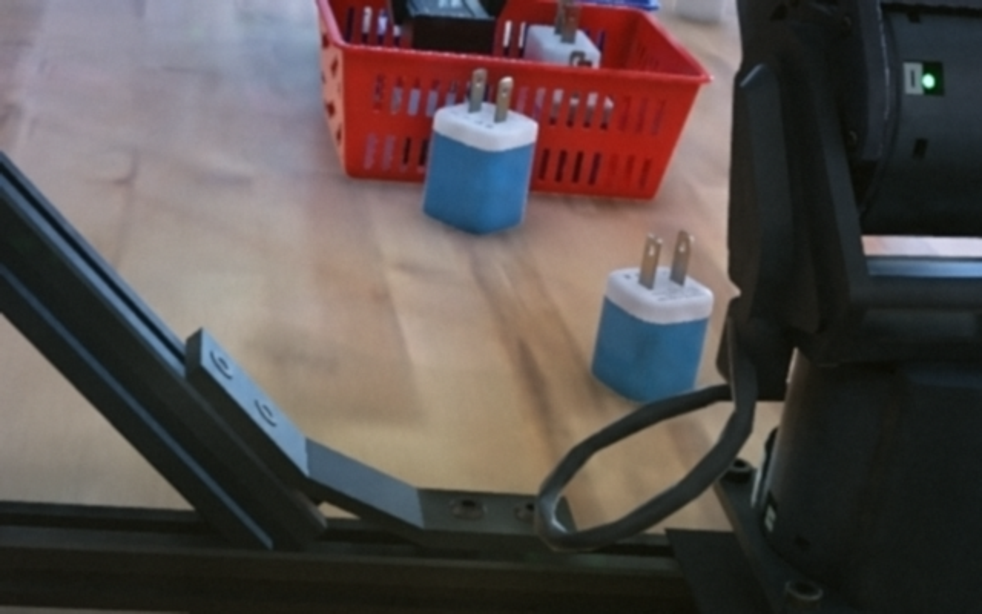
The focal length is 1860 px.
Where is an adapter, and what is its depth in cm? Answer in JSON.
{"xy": [643, 323], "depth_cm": 57.1}
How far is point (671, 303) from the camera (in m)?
0.570
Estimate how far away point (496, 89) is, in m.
0.723
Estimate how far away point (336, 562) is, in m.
0.440
